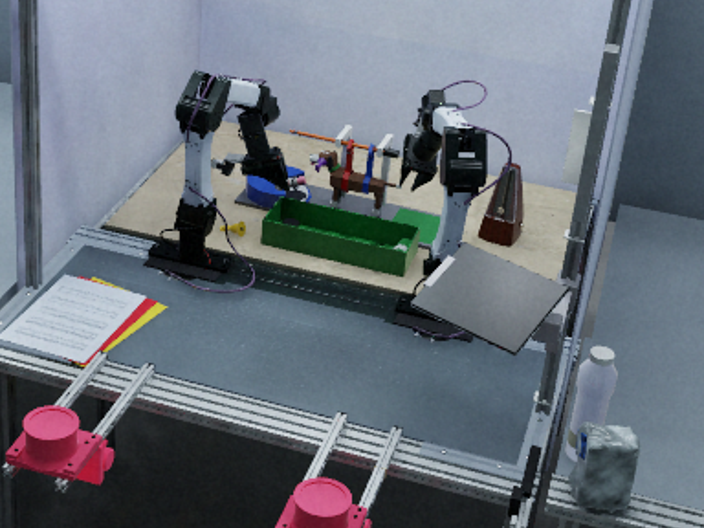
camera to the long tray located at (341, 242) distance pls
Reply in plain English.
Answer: The distance between the camera and the long tray located at (341, 242) comes out to 326 cm.
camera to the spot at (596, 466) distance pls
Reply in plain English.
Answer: The distance between the camera and the spot at (596, 466) comes out to 253 cm.
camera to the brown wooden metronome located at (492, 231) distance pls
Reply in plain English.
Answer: The distance between the camera and the brown wooden metronome located at (492, 231) comes out to 344 cm.
